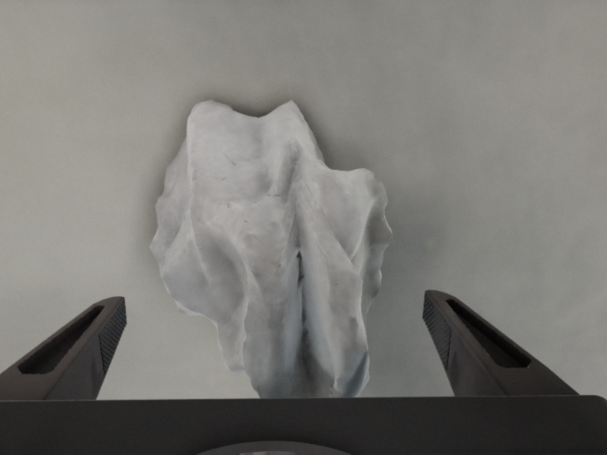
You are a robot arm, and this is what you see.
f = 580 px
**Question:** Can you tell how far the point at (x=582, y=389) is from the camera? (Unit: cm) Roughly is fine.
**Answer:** ~34 centimeters

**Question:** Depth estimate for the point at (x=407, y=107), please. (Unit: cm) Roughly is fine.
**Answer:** ~23 centimeters

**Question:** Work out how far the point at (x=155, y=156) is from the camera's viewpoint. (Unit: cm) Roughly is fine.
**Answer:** ~24 centimeters

